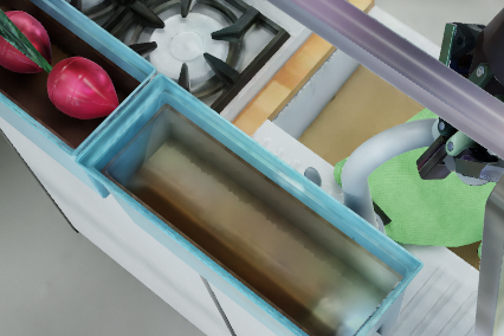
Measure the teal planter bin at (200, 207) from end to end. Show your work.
Real size ≈ 26.8 cm
Endpoints: (117, 115), (389, 329)
Size in pixels = sqrt((389 - 117)^2 + (329 - 115)^2) = 346 px
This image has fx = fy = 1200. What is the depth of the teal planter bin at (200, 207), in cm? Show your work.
Depth = focal length * real size / size in pixels = 1200 * 26.8 / 346 = 92.9 cm
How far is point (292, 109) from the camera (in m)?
1.131
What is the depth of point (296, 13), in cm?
55.8
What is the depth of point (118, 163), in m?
0.946
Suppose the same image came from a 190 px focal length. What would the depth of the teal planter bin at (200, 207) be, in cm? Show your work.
Depth = focal length * real size / size in pixels = 190 * 26.8 / 346 = 14.7 cm
